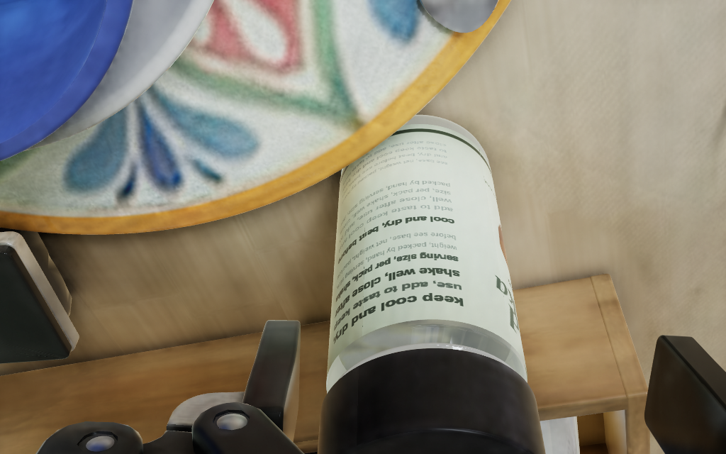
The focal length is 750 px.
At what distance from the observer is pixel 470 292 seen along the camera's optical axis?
0.17m

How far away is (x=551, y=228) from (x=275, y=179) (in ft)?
0.32

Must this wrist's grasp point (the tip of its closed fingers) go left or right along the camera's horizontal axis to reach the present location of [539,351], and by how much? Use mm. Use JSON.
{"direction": "right", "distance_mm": 34}

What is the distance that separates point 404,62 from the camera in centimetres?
19.3

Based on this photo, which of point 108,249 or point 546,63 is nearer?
point 546,63

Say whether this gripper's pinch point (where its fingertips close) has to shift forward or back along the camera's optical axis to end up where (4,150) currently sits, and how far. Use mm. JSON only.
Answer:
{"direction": "back", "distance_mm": 37}

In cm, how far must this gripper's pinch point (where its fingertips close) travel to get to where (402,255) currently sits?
2.7

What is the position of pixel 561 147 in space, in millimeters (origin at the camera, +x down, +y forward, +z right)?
(-24, 231, 61)

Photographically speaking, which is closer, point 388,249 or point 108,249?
point 388,249

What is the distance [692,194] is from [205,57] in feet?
0.52

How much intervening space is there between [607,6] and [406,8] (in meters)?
0.06

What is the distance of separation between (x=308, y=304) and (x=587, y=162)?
11.2 cm

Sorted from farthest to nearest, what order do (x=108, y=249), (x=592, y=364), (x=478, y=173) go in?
(x=108, y=249) > (x=592, y=364) > (x=478, y=173)

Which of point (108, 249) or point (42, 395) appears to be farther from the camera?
point (42, 395)

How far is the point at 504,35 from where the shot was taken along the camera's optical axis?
206 mm

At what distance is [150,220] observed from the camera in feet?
0.75

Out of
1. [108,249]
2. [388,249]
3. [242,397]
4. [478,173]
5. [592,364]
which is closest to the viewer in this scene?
[242,397]

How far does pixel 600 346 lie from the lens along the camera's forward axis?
0.800 ft

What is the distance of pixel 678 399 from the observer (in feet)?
0.49

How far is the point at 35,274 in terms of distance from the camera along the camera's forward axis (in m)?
0.23

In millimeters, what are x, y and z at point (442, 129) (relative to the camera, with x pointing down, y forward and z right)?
(-28, 215, 23)

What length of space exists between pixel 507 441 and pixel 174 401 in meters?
0.16

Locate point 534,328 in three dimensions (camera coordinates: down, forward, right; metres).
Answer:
(0.035, 0.256, 0.058)

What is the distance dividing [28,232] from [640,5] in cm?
19.5

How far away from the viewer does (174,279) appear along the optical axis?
270mm

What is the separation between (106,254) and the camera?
0.861 feet

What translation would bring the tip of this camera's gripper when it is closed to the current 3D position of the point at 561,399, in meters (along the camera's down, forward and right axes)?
(0.025, 0.062, 0.037)
